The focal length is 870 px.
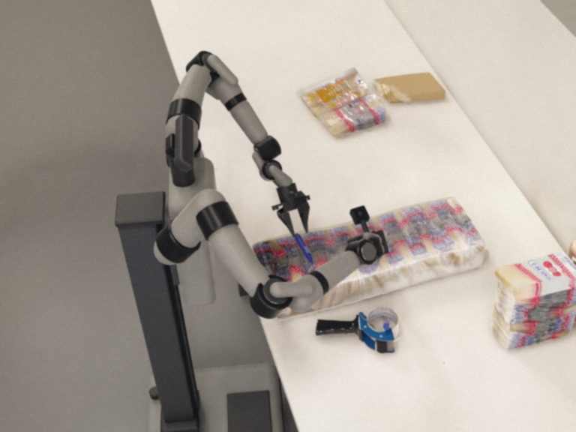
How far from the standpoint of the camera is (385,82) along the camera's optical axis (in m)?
3.15

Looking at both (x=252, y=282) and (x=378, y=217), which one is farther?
(x=378, y=217)

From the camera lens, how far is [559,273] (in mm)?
2236

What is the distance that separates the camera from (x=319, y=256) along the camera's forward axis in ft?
7.99

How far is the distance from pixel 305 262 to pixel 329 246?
9.4 cm

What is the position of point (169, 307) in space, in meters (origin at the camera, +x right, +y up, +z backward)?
(-0.339, -0.262, -2.474)

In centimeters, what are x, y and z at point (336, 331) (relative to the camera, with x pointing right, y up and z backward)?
(13.1, -31.5, -235.5)

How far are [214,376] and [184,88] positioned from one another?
1224 millimetres

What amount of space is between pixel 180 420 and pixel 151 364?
12.78 inches

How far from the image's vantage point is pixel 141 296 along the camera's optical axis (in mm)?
2431

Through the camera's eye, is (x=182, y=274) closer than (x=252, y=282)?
No

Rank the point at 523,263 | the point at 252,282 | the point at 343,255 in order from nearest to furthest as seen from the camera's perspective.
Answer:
the point at 252,282, the point at 343,255, the point at 523,263

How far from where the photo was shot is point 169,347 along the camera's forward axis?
260.2cm

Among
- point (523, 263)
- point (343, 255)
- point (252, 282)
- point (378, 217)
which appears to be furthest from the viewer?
point (378, 217)

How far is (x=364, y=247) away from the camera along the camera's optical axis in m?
2.14

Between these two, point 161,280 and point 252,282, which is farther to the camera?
point 161,280

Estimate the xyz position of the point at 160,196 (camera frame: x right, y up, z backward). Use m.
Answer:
(-0.334, 0.050, -2.283)

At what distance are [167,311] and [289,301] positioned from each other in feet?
1.99

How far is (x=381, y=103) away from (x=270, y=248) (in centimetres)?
84.7

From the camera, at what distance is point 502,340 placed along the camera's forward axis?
2.32 metres

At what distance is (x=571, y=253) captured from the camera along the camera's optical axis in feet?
7.57

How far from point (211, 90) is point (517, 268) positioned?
0.97 metres

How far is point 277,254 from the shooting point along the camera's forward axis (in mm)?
2449
